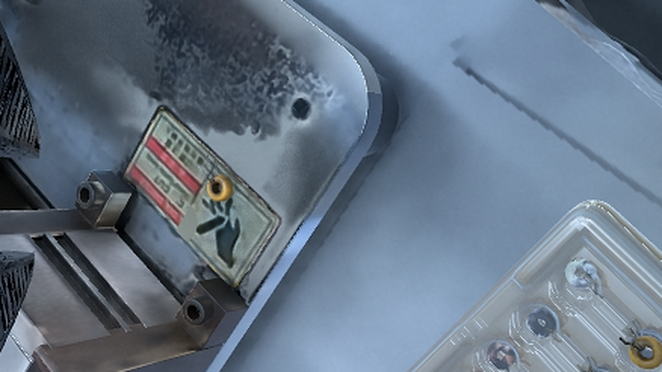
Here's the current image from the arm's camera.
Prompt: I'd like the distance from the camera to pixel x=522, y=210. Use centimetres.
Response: 27 centimetres

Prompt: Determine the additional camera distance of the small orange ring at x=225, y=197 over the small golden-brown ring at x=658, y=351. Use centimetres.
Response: 4 centimetres

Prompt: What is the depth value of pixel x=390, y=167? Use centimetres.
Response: 29 centimetres

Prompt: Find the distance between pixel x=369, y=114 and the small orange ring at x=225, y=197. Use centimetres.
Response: 6 centimetres

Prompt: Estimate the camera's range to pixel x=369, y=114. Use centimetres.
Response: 25 centimetres

